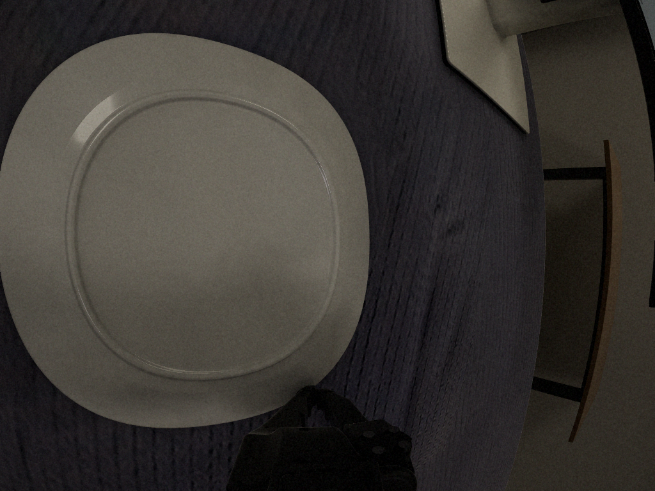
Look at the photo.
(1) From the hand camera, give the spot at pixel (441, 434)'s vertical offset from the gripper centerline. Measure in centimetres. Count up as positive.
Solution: -11.6
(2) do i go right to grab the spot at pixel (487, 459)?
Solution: yep
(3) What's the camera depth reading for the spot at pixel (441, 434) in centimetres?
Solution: 29.2
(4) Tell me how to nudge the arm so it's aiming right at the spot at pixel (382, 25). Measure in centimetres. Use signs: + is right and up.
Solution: (3.5, 24.5)
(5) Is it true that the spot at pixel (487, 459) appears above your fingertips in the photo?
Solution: nope
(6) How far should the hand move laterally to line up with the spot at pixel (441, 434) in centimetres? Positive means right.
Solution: 10.9
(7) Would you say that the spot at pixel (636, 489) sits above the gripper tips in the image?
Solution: nope
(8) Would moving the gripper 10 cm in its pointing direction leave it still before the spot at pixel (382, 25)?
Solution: nope
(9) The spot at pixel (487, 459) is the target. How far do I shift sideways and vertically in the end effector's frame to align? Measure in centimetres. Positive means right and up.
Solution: (23.1, -25.2)
